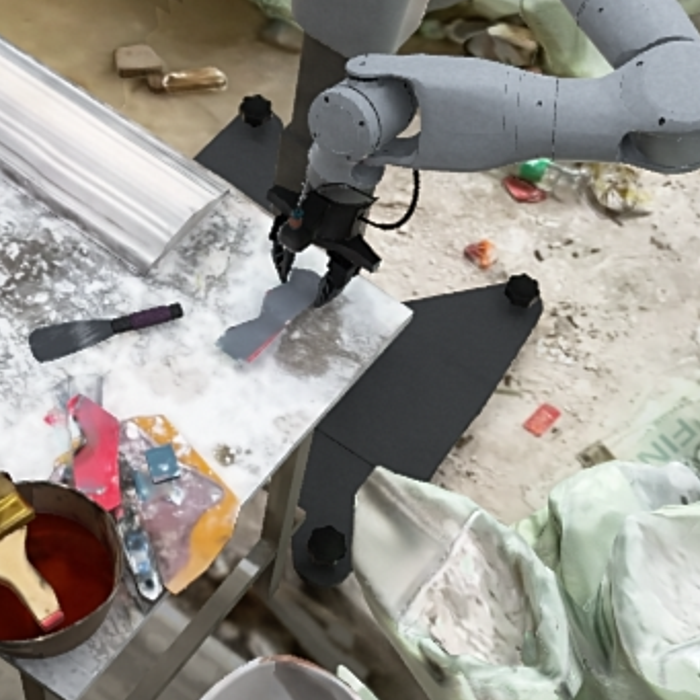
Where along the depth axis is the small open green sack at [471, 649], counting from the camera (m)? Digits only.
1.91
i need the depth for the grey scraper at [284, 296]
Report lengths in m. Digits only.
1.65
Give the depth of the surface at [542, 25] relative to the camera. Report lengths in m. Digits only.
2.94
